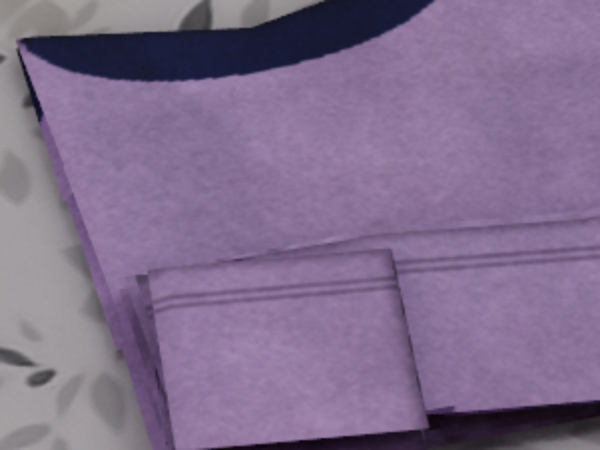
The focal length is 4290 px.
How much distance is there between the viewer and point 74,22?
157.5cm

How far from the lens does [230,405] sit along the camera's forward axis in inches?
54.90

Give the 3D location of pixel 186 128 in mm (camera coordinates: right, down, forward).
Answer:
(-40, -34, 1521)

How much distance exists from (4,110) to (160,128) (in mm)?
60

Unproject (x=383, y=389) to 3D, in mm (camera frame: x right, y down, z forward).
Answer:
(27, 54, 1401)

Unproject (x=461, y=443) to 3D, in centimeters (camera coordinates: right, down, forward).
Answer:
(5.4, 7.3, 143.2)

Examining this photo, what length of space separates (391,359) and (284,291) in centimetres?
4.6

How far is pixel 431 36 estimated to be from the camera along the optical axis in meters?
1.558

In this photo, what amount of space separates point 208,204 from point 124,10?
4.55 inches

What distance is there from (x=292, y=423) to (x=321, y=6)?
23.0 cm

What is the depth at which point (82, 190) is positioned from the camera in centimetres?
150.0

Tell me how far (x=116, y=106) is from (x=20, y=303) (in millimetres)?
94

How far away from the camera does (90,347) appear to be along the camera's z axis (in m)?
1.460

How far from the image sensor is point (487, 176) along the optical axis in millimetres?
1507

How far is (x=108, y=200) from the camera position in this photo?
4.907ft

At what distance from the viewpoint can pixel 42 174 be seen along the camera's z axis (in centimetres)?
151.9

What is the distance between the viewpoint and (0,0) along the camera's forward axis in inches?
62.30

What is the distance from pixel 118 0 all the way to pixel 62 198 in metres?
0.109
